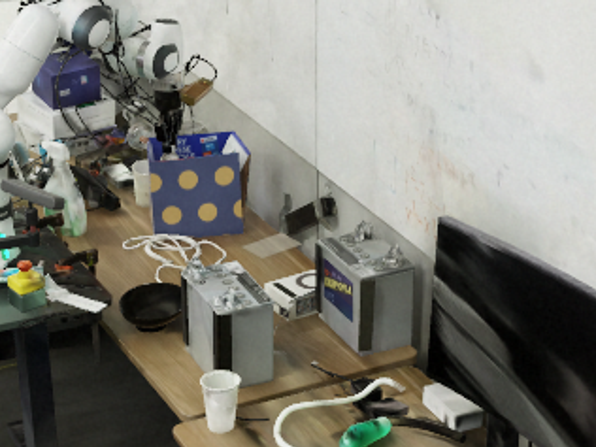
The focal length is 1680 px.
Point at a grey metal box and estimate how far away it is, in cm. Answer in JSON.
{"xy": [229, 332], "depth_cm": 369.1}
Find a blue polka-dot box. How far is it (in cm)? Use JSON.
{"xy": [208, 206], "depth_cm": 445.4}
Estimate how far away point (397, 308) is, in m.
3.87
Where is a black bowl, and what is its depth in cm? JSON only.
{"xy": [132, 304], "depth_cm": 408.0}
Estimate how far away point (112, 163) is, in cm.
496.2
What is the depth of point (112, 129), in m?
5.21
